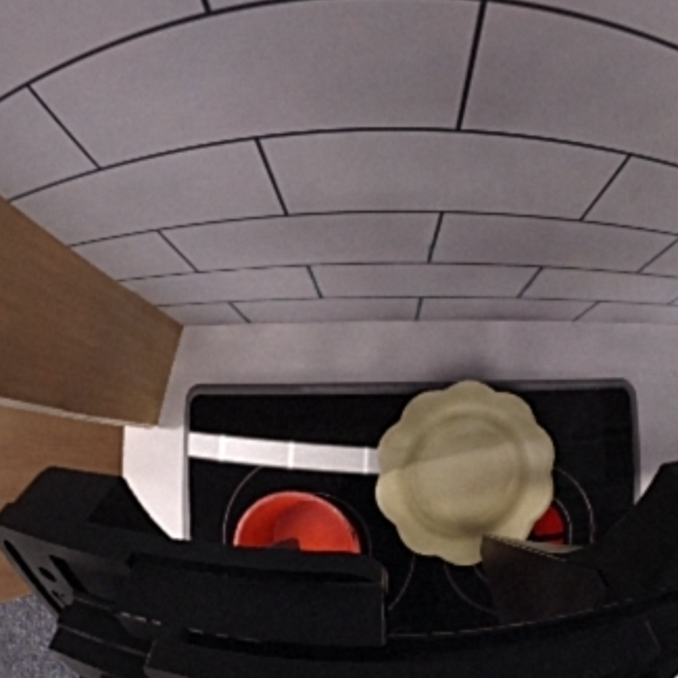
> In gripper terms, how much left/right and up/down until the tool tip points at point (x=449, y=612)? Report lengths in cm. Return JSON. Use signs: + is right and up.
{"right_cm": 3.3, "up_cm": -7.4}
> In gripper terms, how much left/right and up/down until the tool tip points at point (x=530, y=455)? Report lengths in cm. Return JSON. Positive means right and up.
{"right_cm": 7.6, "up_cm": 0.1}
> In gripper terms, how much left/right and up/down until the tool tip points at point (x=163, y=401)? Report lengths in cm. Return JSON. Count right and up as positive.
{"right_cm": -13.7, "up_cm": 1.8}
